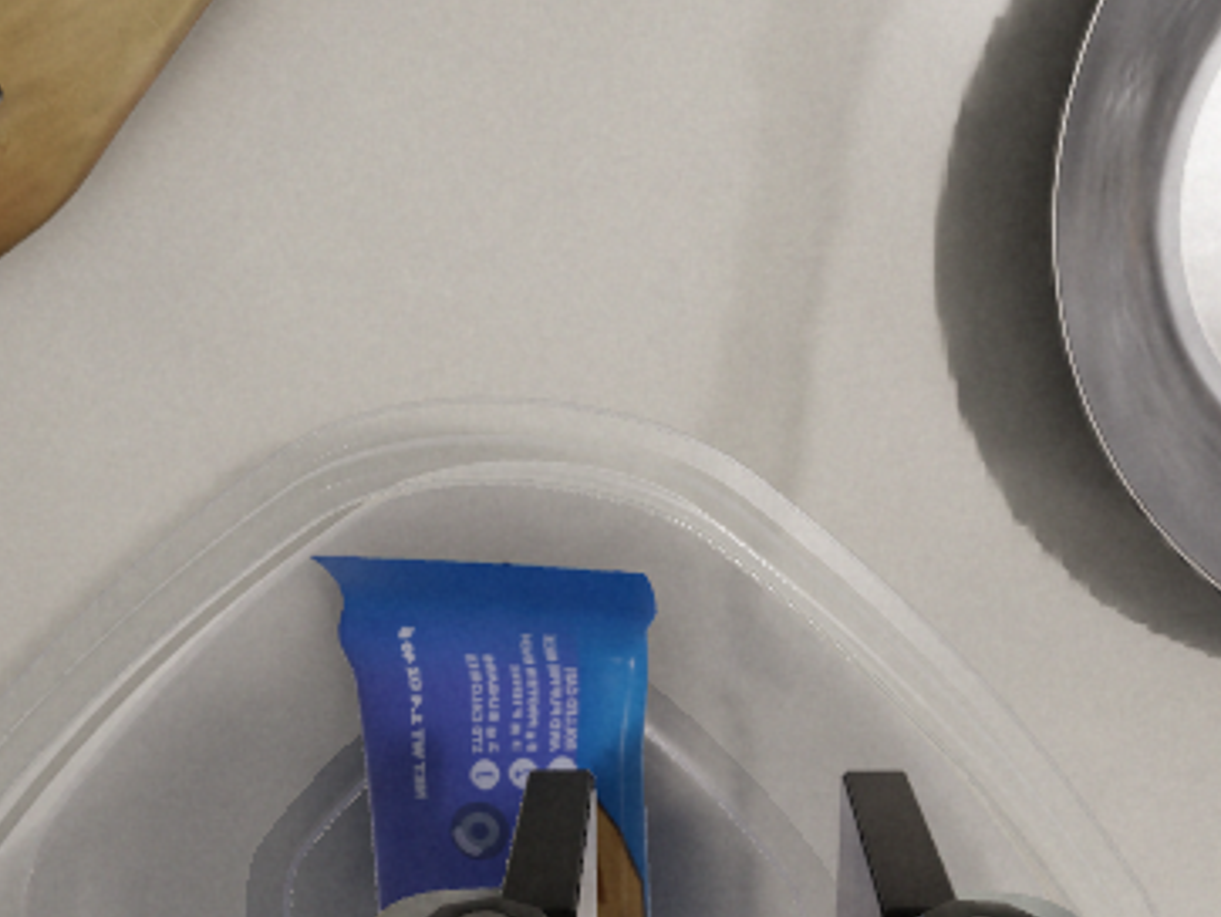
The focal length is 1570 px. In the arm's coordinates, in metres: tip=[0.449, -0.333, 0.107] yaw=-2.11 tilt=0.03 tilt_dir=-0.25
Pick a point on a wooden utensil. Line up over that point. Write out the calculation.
Wooden utensil: at (62, 42)
Spot straight below the gripper: (707, 664)
Offset right in the image ≈ -0.092 m
Offset up in the image ≈ 0.094 m
Image right, in the arm's axes = (cos(yaw), sin(yaw)) = (cos(-2.11), sin(-2.11)) = (-0.513, -0.858)
Image up, in the arm's axes = (-sin(yaw), cos(yaw)) = (0.858, -0.513)
Move = offset right * image right + offset up * image up = -0.092 * (-0.513, -0.858) + 0.094 * (0.858, -0.513) = (0.128, 0.031) m
Target = tip + move = (0.449, -0.333) + (0.128, 0.031) = (0.577, -0.302) m
Length of the move = sqrt(0.128^2 + 0.031^2) = 0.132 m
Lined up already (within 0.02 m)? 0.132 >= 0.02, so no
